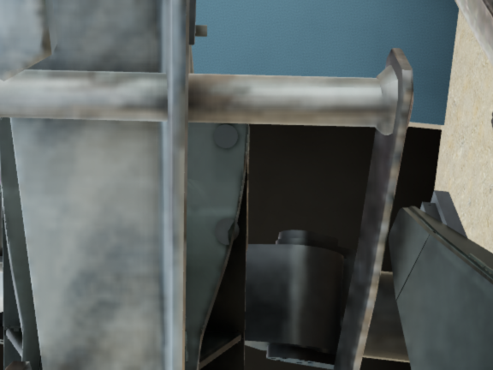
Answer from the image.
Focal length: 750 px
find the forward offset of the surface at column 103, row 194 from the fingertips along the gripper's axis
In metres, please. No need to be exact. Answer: 0.01 m from the fingertips.
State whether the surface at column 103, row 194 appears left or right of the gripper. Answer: Looks like left.
